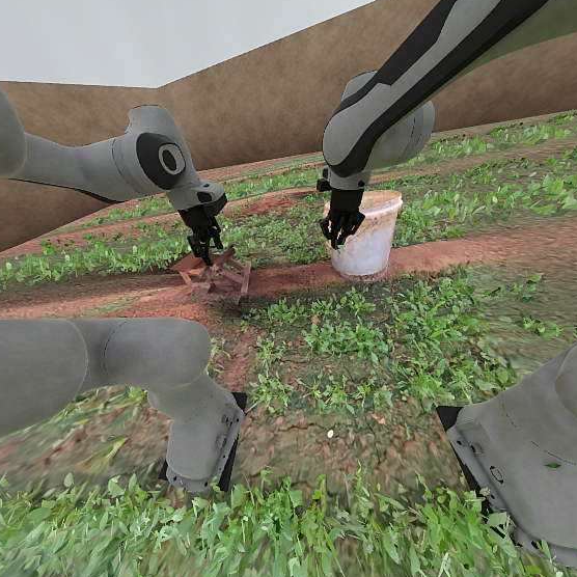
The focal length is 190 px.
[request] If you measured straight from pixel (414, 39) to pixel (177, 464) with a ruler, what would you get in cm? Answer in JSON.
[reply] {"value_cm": 75.4}
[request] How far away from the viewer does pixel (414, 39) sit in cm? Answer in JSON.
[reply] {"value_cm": 21.1}
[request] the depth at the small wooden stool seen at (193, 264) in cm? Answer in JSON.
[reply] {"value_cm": 83.3}
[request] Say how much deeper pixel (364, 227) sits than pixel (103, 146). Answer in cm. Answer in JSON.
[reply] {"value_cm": 38.5}
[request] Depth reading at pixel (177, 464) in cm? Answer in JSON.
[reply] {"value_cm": 39.3}
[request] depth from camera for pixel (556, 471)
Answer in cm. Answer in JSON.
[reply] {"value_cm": 32.1}
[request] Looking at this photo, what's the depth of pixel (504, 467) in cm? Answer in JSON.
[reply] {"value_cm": 35.6}
